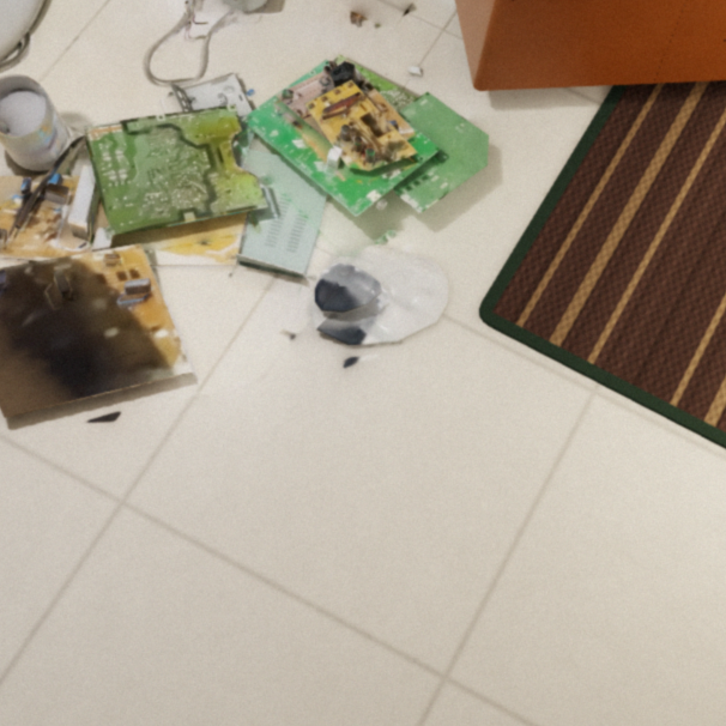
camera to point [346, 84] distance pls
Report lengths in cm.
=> 231
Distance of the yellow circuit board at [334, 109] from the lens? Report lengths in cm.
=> 228
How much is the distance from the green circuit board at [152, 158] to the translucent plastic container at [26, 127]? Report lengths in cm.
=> 18
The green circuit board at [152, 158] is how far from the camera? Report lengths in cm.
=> 227
